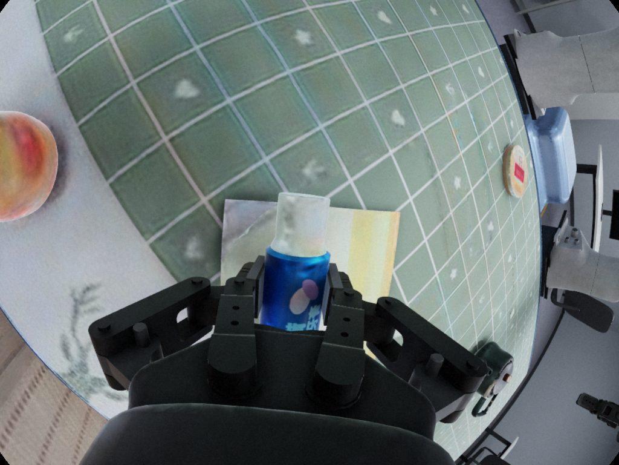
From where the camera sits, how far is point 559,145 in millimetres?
383

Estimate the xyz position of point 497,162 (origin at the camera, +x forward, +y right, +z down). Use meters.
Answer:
(0.288, 0.261, -0.097)

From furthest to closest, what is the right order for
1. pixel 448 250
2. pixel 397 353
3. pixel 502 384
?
pixel 502 384
pixel 448 250
pixel 397 353

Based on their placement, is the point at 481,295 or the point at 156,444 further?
the point at 481,295

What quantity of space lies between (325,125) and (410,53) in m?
0.133

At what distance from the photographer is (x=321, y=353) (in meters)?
0.062

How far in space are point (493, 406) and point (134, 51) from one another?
1.020 metres

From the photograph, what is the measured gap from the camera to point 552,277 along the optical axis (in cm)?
46.2

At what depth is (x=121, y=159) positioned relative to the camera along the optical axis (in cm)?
13.3

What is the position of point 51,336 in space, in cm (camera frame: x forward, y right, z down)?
(12.1, -20.2, 8.1)

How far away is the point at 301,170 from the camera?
183 mm

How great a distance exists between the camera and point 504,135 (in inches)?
11.44

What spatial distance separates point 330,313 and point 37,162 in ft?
0.559

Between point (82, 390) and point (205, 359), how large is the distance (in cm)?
20.5

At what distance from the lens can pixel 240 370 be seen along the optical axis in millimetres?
52

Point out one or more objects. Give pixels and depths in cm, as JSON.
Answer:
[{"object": "round tin", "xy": [511, 160], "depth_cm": 28.0}, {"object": "teapot lid", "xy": [509, 369], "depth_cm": 29.5}]

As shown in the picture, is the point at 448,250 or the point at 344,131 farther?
the point at 448,250

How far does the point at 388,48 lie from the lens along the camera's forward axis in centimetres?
19.4
